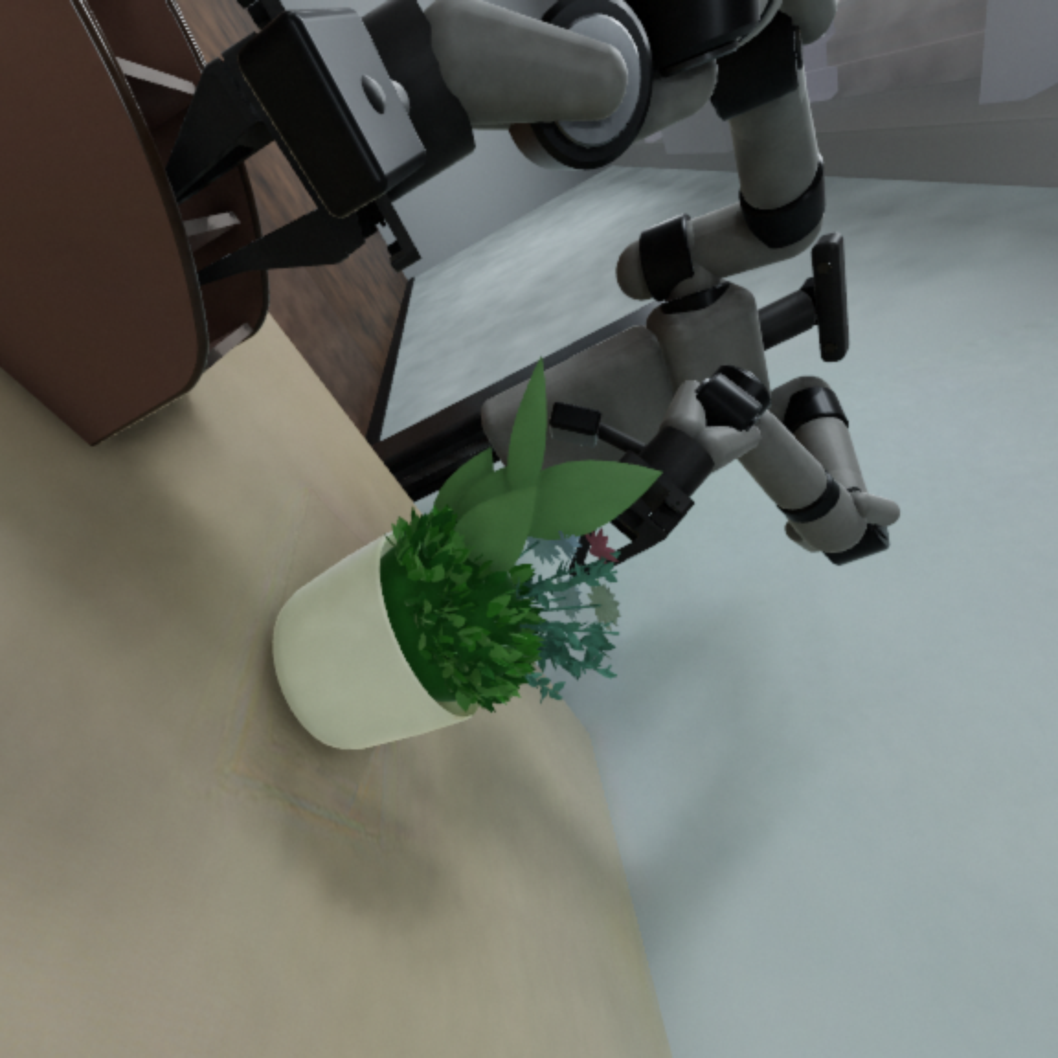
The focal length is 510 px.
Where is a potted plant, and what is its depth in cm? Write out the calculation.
Pixel: (419, 652)
Edge pixels: (338, 747), (632, 464)
Apparent span = √((632 - 338)² + (747 - 464)²) = 408 px
Real span ≈ 22.8 cm
Distance from the camera = focal length · real span / apparent span = 510 · 22.8 / 408 = 28.5 cm
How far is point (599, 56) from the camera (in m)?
0.196
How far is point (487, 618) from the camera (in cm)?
27.5
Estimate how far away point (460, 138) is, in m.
0.217
